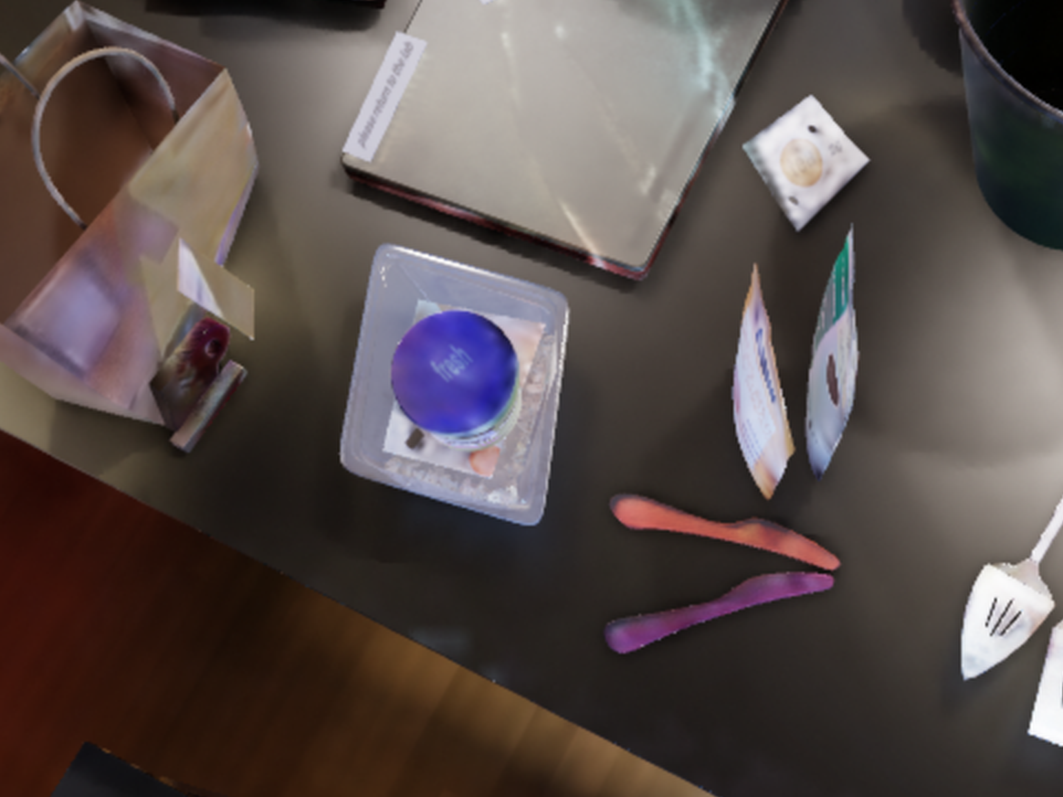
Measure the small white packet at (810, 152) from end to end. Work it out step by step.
True span ≈ 8.2 cm
Endpoints: (769, 189), (839, 128)
Span in pixels = √((839 − 769)² + (189 − 128)²) = 93 px
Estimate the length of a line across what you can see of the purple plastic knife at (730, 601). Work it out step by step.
True span ≈ 16.8 cm
Endpoints: (605, 641), (817, 574)
Span in pixels = √((817 − 605)² + (641 − 574)²) = 222 px
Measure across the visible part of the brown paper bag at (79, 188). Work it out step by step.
True span ≈ 29.2 cm
Endpoints: (79, 0), (79, 404)
Span in pixels = 404 − 0 = 404 px
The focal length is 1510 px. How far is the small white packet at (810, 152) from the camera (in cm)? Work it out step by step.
Distance from the camera = focal length × true span / span in pixels = 1510 × 8.2 / 93 = 133.1 cm
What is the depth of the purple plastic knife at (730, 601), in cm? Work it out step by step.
Distance from the camera = focal length × true span / span in pixels = 1510 × 16.8 / 222 = 114.3 cm
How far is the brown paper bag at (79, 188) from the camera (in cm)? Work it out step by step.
Distance from the camera = focal length × true span / span in pixels = 1510 × 29.2 / 404 = 109.1 cm
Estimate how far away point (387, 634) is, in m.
1.904
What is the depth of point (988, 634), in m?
1.115
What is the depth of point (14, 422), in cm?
119.7
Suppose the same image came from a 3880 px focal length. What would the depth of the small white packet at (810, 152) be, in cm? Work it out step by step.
Distance from the camera = focal length × true span / span in pixels = 3880 × 8.2 / 93 = 342.1 cm
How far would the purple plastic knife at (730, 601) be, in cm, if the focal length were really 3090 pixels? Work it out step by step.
Distance from the camera = focal length × true span / span in pixels = 3090 × 16.8 / 222 = 233.8 cm
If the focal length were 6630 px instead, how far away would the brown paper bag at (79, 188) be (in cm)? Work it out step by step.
Distance from the camera = focal length × true span / span in pixels = 6630 × 29.2 / 404 = 479.2 cm
